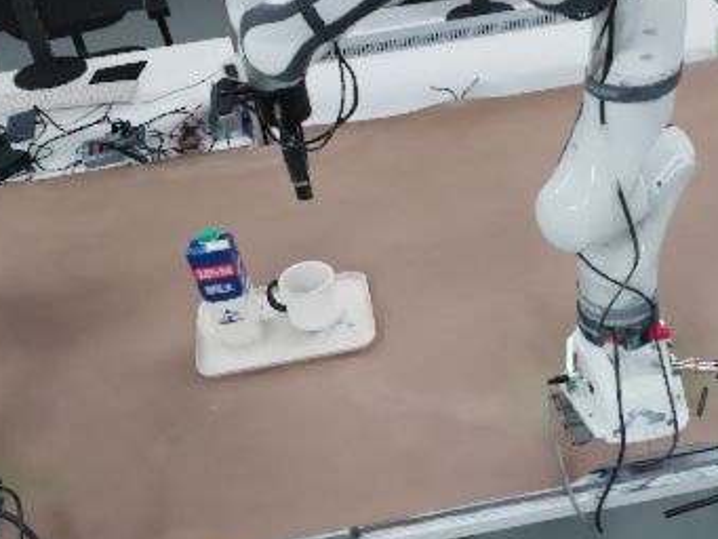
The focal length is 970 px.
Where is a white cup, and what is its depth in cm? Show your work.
Position in the image: (297, 287)
Edges: (296, 264), (307, 330)
Apparent size = sqrt((307 - 296)**2 + (330 - 264)**2) = 67 px
Real size ~ 12.0 cm
Distance from the camera = focal length * real size / apparent size = 970 * 12.0 / 67 = 173.7 cm
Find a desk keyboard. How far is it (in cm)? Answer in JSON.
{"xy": [100, 93], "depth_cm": 252.7}
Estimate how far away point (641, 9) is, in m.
1.055
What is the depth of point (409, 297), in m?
1.744
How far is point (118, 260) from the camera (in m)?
1.922
